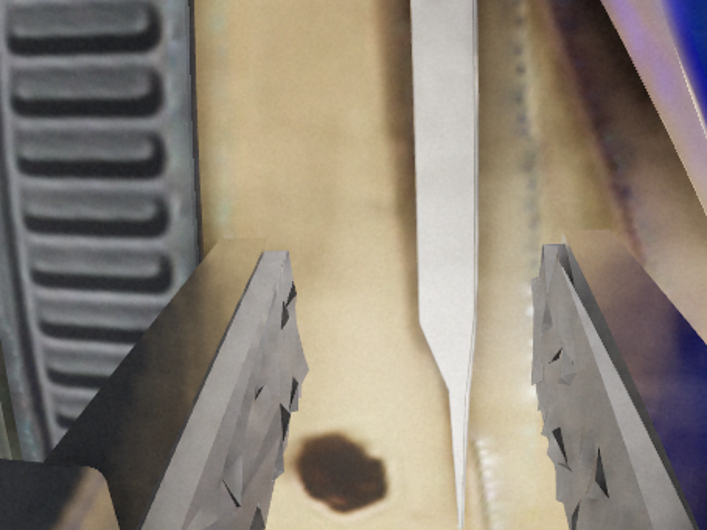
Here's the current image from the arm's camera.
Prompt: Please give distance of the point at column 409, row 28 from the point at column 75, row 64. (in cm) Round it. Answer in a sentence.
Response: The straight-line distance between the point at column 409, row 28 and the point at column 75, row 64 is 3 centimetres.

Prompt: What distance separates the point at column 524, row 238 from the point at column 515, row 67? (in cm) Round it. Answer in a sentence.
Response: In the real scene, the point at column 524, row 238 and the point at column 515, row 67 are separated by 2 centimetres, point to point.

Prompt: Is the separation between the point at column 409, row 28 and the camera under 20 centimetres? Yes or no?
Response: Yes.

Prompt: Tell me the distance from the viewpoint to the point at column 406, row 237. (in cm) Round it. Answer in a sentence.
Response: Measured from the camera, the point at column 406, row 237 is 8 centimetres away.

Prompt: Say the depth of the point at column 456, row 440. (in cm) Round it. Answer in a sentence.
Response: In this image, the depth of the point at column 456, row 440 is roughly 9 centimetres.

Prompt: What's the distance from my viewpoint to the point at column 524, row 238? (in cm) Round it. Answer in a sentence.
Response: The point at column 524, row 238 appears at a camera distance of 8 centimetres.

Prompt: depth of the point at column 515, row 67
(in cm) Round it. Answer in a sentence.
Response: In camera coordinates, the point at column 515, row 67 has a depth of 8 centimetres.

